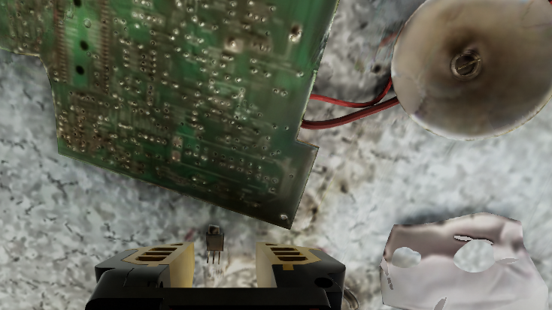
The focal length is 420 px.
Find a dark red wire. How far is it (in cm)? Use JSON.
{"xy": [323, 126], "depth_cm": 18.2}
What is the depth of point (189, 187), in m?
0.19
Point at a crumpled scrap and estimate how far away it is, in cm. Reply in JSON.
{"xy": [513, 282], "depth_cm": 22.3}
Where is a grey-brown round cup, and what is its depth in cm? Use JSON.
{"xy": [443, 67], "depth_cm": 17.2}
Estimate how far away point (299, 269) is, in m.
0.14
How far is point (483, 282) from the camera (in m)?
0.23
